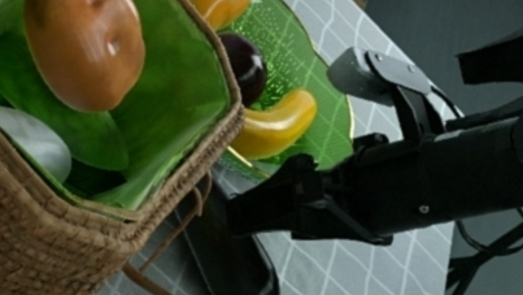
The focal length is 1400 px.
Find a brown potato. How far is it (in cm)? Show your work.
Position in the image: (96, 61)
Opposite edges: (28, 48), (141, 25)
Size in pixels = sqrt((141 - 28)^2 + (48 - 25)^2) = 115 px
Actual size ≈ 6.8 cm
Distance from the camera = focal length * actual size / size in pixels = 1400 * 6.8 / 115 = 82.8 cm
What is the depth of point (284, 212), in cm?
92.1
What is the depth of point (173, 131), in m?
0.915
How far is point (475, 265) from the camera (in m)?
2.125
